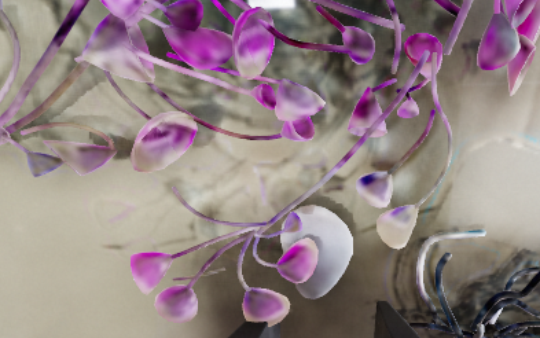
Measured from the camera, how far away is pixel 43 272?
131mm

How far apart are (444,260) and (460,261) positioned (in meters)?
0.015

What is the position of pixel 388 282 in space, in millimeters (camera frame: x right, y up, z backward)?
(36, -35, -116)

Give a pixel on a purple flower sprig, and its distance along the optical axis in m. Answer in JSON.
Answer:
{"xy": [252, 47], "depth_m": 0.077}

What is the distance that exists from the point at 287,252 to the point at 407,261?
41 mm

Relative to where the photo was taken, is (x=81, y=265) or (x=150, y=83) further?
(x=81, y=265)

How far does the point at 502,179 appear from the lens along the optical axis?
0.099 m

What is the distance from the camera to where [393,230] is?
0.084m

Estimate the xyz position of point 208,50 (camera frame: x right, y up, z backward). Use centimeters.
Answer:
(-1.0, 2.1, -7.5)

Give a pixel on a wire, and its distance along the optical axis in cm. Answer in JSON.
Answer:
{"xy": [429, 301], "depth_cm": 11.2}

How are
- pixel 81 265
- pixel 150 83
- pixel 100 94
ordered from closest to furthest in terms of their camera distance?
pixel 150 83
pixel 100 94
pixel 81 265

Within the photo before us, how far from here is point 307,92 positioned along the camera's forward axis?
80 millimetres

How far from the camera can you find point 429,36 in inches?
3.04

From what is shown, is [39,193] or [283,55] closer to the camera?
[283,55]

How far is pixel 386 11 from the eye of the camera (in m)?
0.089

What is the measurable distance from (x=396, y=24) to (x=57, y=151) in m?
0.075

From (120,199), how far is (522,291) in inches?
4.49

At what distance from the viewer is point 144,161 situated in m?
0.087

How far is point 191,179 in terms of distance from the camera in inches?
4.42
